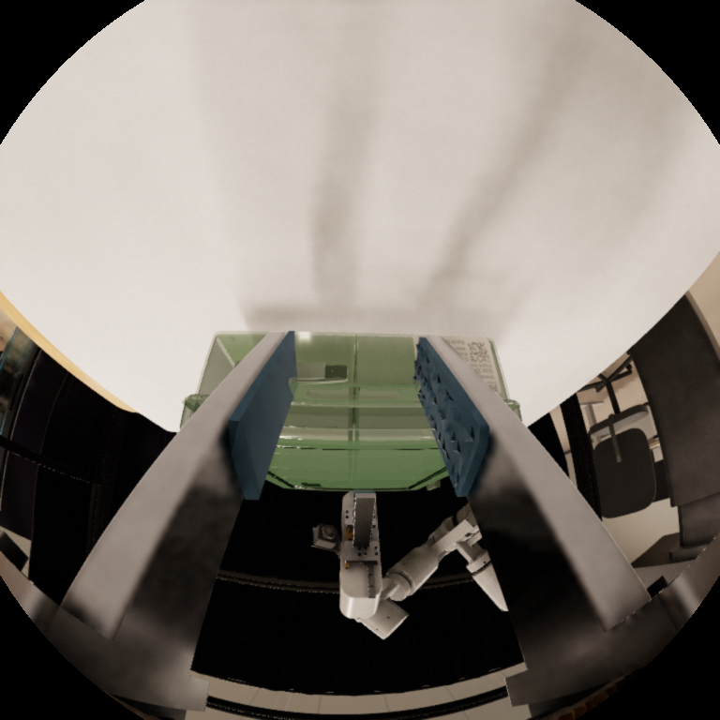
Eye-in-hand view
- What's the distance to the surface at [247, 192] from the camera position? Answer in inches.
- 3.2 in
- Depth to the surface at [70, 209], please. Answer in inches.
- 2.7 in
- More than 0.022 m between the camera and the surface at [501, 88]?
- Yes
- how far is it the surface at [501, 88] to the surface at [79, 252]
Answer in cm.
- 18.6 cm
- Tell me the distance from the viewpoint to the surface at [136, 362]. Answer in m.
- 0.180 m
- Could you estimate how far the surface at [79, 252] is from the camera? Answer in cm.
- 8.8 cm
